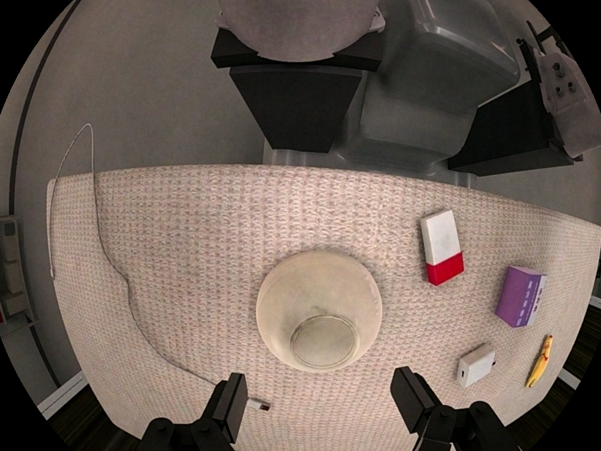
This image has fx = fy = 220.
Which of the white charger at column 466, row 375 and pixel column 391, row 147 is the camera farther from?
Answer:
Pixel column 391, row 147.
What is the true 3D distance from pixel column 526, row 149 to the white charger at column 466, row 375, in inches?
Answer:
Roughly 15.9 in.
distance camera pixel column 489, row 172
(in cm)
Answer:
Roughly 44.6 cm.
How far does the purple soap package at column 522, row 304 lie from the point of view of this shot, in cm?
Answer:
Roughly 15.5 cm.
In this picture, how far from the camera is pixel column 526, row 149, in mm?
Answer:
Roughly 240 mm.
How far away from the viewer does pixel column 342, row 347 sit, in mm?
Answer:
Roughly 147 mm.
